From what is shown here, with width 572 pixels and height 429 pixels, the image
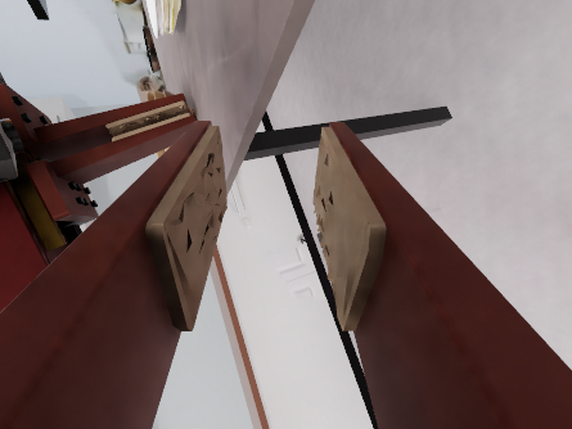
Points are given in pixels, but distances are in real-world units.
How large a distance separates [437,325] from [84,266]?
32 mm

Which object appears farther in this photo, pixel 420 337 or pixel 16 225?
pixel 16 225

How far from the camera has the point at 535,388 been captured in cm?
1.8

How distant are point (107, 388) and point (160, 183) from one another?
2.4 cm

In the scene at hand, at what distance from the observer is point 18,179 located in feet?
0.340

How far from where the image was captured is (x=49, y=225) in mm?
107

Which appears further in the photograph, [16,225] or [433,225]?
[16,225]

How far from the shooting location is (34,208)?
4.14 inches

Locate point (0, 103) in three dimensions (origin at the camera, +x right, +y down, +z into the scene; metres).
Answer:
(-0.116, -0.046, 0.101)

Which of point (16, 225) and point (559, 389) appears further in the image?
point (16, 225)

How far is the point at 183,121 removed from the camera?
0.131 meters

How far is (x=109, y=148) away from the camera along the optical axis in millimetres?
120

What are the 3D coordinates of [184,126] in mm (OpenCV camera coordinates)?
(-52, -46, 133)

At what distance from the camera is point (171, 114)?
137 millimetres

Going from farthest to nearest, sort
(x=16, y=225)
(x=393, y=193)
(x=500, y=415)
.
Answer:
(x=16, y=225), (x=393, y=193), (x=500, y=415)

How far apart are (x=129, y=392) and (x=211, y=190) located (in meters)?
0.035

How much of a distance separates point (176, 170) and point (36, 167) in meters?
0.108

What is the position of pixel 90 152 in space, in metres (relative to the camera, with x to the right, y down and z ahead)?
(-0.090, -0.029, 0.117)

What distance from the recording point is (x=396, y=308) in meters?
0.030

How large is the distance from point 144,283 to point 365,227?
0.089ft

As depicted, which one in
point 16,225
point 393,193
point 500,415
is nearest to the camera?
point 500,415

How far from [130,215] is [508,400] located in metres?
0.037

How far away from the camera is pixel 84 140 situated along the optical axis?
125mm
